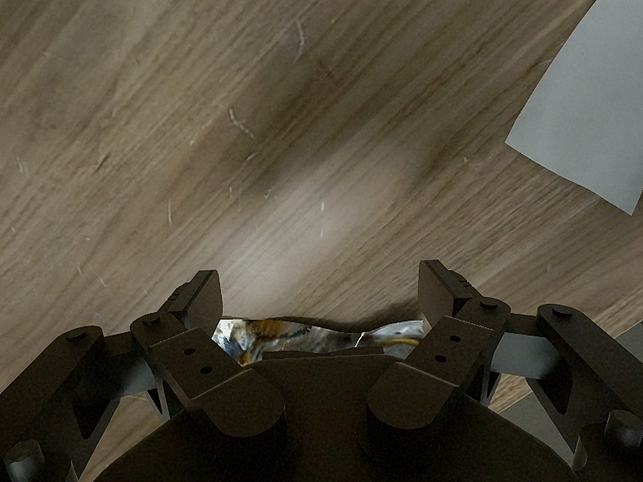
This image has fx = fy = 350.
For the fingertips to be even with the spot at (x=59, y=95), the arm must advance 3 inches.
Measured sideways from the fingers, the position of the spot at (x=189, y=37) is 3 inches left.
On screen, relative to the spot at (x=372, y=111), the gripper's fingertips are lower.
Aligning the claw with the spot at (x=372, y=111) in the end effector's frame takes 1 inch right and 3 inches up.
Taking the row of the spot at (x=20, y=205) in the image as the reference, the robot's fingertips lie below it.
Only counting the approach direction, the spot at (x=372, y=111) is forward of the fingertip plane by 3 inches.
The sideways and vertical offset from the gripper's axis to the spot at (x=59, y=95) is 6 inches left and 3 inches up.
